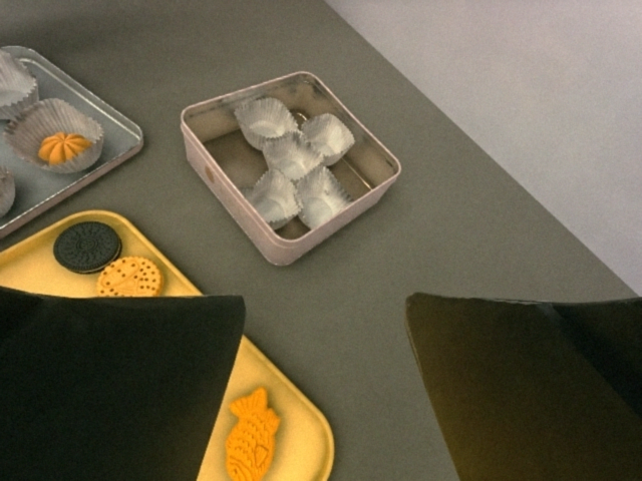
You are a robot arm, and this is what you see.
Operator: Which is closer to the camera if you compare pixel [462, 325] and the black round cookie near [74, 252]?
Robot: Pixel [462, 325].
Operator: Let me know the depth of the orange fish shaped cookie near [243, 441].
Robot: 21 centimetres.
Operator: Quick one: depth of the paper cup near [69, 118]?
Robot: 29 centimetres.
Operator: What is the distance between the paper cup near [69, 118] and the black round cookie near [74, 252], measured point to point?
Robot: 15 centimetres.
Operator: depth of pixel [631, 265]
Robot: 43 centimetres.
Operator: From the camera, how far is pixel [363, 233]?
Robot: 35 centimetres.
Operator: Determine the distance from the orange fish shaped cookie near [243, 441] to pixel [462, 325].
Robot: 22 centimetres.
